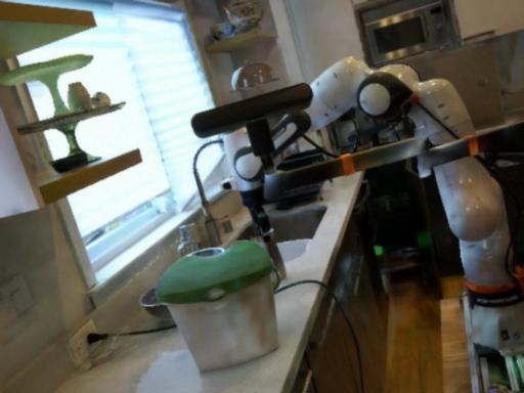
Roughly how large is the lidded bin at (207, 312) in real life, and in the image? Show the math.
Actual size ≈ 26.3 cm
Edges: (208, 256), (240, 364)
Size in the image = √((240 - 208)² + (364 - 256)²) = 113 px
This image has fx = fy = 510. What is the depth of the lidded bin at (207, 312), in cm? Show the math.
Distance from the camera = focal length × actual size / size in the image = 510 × 26.3 / 113 = 118.7 cm
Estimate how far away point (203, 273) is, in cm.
115.9
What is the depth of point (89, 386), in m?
1.274
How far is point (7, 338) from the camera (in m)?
1.211
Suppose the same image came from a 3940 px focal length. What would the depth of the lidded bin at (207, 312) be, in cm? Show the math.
Distance from the camera = focal length × actual size / size in the image = 3940 × 26.3 / 113 = 917.0 cm
